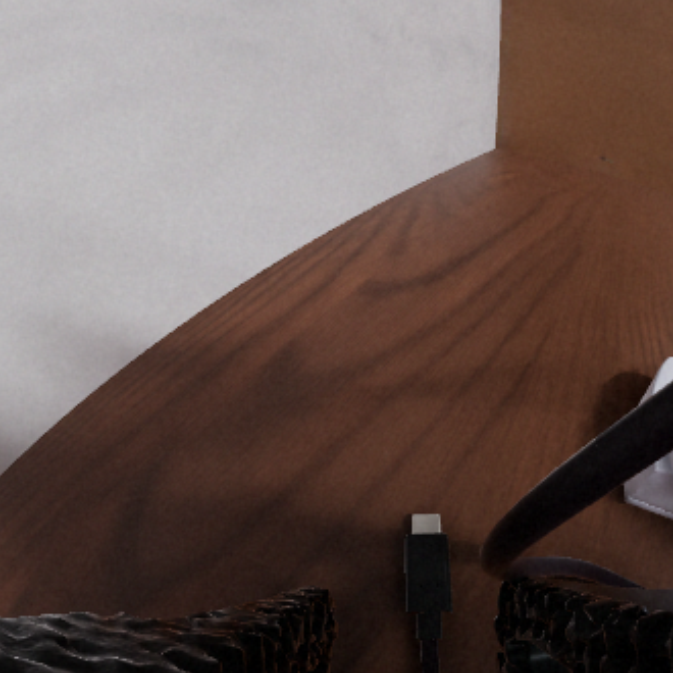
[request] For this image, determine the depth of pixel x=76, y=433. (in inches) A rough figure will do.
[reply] 6in
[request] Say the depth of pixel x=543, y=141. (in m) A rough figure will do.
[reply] 0.40m
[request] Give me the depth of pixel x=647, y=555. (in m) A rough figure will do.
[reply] 0.08m
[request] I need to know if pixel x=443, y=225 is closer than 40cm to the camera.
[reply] Yes
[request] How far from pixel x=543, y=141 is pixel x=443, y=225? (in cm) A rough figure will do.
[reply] 29cm
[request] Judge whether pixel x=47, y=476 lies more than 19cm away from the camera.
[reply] No
